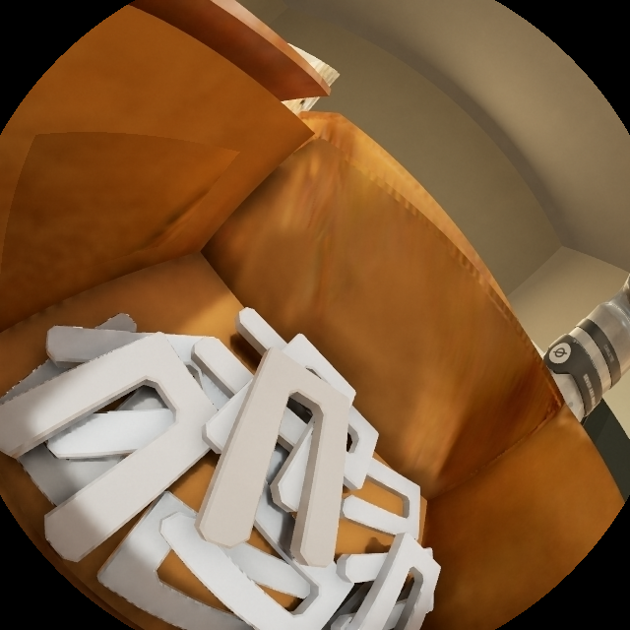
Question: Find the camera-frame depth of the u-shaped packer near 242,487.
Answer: 3.6cm

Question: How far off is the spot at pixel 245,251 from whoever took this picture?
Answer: 9.5cm

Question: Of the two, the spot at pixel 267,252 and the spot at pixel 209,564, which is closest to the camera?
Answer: the spot at pixel 209,564

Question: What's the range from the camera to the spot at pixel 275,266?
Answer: 9.2cm

